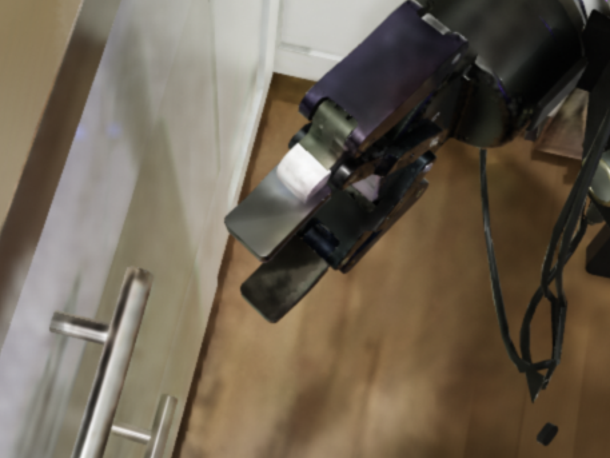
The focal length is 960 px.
Operator: How far are pixel (224,75) and pixel (138,390) from each other? In inches, please.
Robot: I get 10.3 inches.
Operator: Tell me how far into the scene pixel (224,75) sits, measured from the camera. In inches, please.
Robot: I'd say 30.2 inches.
Operator: Camera distance of pixel (83,140)? In inches, please.
Robot: Roughly 15.1 inches from the viewpoint.
Operator: what is distance of pixel (70,44) to the camera
In inches, please.
Robot: Around 11.9 inches.
